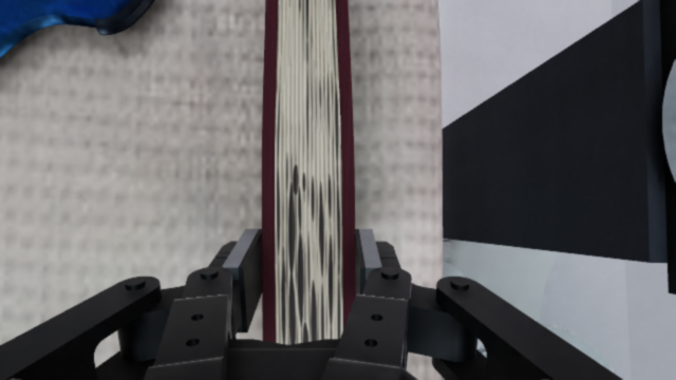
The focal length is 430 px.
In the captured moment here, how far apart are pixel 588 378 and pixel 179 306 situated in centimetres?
8.3

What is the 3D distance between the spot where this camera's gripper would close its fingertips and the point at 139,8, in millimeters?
133

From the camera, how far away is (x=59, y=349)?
89 millimetres

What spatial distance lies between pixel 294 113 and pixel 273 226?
0.137ft

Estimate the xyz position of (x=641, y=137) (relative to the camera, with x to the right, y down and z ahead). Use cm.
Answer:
(16.0, -2.8, 22.6)

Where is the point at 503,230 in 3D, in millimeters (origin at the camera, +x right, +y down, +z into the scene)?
(145, 36, 375)

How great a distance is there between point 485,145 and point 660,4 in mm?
200

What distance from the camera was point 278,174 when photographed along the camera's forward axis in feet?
0.510

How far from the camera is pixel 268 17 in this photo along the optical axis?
0.511 ft

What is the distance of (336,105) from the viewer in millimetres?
157

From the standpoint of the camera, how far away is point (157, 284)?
0.377ft

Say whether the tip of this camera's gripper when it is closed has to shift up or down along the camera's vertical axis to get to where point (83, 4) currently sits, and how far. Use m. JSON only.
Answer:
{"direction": "up", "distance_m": 0.105}

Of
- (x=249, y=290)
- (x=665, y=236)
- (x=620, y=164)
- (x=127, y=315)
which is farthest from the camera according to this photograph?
(x=620, y=164)

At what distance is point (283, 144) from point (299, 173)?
1.2cm

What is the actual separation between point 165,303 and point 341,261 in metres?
0.063

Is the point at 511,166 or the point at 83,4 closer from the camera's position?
the point at 83,4

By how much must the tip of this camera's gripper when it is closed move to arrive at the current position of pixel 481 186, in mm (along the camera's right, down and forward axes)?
(153, -29, 265)

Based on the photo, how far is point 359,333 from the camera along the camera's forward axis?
0.278ft

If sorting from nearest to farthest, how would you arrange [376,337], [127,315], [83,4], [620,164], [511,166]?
[376,337]
[127,315]
[83,4]
[620,164]
[511,166]

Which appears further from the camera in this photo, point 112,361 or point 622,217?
point 622,217

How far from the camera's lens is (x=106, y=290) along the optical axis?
0.112 m

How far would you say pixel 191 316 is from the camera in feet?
0.297

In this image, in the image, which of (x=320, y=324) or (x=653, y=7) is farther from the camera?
(x=653, y=7)

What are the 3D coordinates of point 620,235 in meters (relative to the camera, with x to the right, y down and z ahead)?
(0.157, 0.026, 0.238)

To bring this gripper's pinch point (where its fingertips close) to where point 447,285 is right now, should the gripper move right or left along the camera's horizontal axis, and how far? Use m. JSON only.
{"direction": "right", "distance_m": 0.040}

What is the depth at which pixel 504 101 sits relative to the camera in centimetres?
38.2

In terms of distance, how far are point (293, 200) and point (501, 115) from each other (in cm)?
29.3
